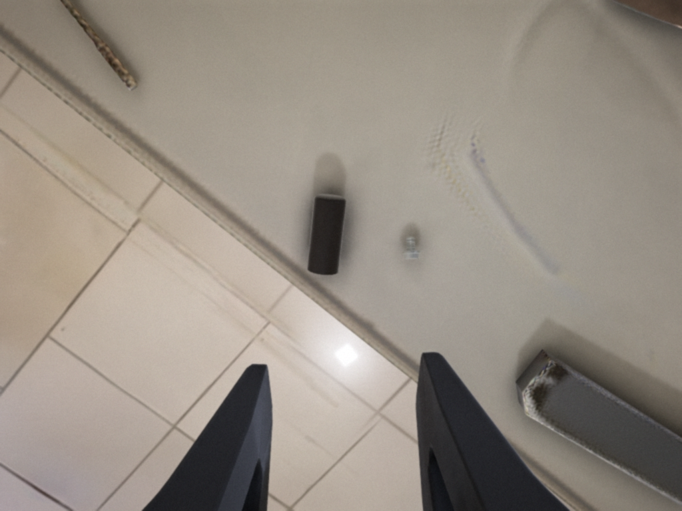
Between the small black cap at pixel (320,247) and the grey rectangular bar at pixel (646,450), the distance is 13 cm.
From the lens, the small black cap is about 17 cm away.
